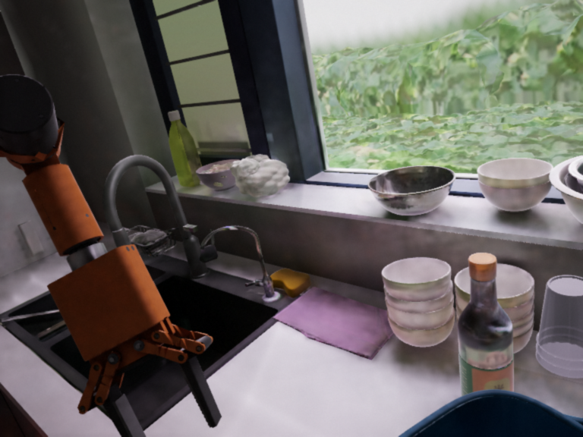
the purple cloth located at (335, 319) distance to camera:
886mm
straight-line distance the steel bowl located at (404, 188) to the spot at (70, 116):
1264mm
the spot at (66, 282) depth (from camera):
418mm
camera proximity the dark bottle located at (484, 337) vs the steel bowl located at (404, 188):
the dark bottle
measured depth of the spot at (29, 158):
403mm
